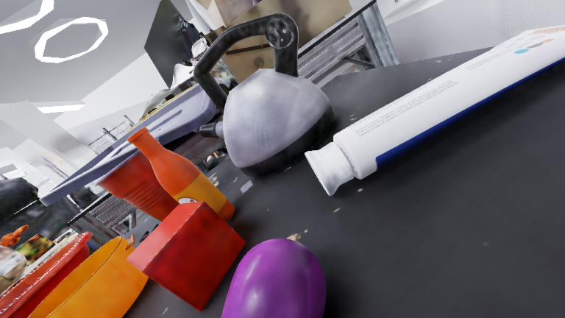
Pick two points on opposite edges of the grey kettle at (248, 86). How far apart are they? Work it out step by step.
Physical span ≈ 15.1 cm
Edges: (224, 30), (283, 167)
Span in pixels = √((283 − 224)² + (167 − 30)²) = 149 px
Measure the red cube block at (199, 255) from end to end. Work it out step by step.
Physical span ≈ 6.1 cm
Edges: (157, 226), (226, 273)
Span in pixels = √((226 − 157)² + (273 − 226)²) = 83 px
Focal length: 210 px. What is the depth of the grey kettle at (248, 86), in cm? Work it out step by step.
Distance from the camera = focal length × physical span / span in pixels = 210 × 15.1 / 149 = 21.3 cm
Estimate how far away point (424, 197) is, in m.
0.105
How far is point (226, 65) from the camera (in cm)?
62.6
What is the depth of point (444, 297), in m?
0.072
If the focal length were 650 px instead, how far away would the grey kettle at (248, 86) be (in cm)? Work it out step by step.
Distance from the camera = focal length × physical span / span in pixels = 650 × 15.1 / 149 = 65.9 cm
